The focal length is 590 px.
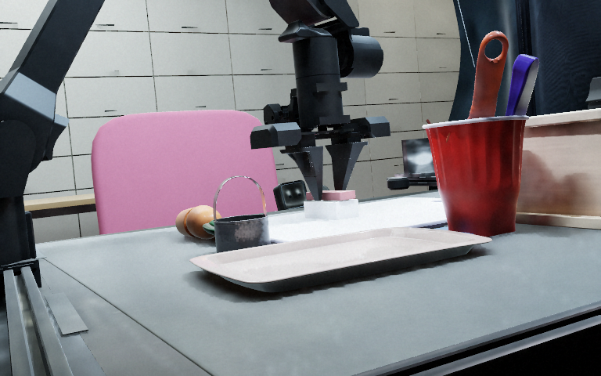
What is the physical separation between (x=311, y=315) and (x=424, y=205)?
1.674ft

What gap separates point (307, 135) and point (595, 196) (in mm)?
326

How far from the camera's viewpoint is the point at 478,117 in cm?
53.4

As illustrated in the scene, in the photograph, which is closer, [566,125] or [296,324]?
[296,324]

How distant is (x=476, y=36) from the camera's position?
153.2 centimetres

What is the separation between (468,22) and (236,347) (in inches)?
56.24

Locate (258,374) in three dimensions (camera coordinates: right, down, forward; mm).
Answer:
(-18, 79, 251)

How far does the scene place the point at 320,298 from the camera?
0.375 m

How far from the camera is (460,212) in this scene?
0.558 meters

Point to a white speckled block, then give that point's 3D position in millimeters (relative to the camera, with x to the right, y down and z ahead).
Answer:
[350,207], at (63, 25, 742)

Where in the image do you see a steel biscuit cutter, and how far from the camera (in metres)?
[229,236], 0.568 metres

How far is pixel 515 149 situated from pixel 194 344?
37.0 cm

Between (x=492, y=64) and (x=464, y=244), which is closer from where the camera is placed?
(x=464, y=244)

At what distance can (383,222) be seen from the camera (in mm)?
668

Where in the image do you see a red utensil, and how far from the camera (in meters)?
[483, 82], 0.513 meters

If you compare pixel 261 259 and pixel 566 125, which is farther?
pixel 566 125

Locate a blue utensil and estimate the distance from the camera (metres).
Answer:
(526, 81), 0.518 metres

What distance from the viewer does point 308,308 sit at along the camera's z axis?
352mm

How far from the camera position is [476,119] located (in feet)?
1.734

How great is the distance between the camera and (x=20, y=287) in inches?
16.81

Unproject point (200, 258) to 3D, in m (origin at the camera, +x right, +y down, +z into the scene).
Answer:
(-0.083, 0.059, 0.495)

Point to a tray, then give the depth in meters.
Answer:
[350,248], 0.532 meters
